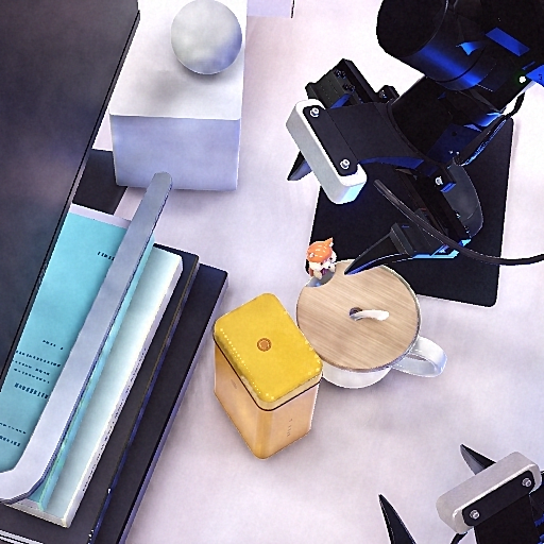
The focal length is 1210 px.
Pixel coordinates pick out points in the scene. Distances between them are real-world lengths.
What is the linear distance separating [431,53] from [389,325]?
1.006 feet

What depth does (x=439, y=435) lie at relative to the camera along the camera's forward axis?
3.442 feet

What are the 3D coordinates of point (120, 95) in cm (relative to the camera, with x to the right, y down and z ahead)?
(-13.2, -15.4, 105.9)

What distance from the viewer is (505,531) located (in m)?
0.83

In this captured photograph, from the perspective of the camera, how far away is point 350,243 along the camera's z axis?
1.13m

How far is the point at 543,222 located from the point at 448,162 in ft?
1.06

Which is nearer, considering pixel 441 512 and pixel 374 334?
pixel 441 512

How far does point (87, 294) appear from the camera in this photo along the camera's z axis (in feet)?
3.26

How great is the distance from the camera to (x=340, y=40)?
4.097 feet

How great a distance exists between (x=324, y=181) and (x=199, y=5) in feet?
1.04

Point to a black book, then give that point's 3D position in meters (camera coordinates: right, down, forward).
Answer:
(103,485), at (-0.134, 0.170, 0.966)

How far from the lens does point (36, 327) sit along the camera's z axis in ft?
3.21

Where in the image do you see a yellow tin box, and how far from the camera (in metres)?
(255,427), 0.980 metres

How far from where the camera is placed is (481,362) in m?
1.08

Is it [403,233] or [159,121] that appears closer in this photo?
[403,233]

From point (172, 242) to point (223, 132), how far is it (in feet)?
0.40

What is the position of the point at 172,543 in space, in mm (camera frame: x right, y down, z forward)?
(-81, 222, 993)

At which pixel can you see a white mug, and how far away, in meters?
(435, 353), 1.012 meters

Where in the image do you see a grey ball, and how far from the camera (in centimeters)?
(213,22), 104.4 centimeters

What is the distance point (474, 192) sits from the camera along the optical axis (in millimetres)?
1135

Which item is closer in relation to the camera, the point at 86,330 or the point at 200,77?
the point at 86,330
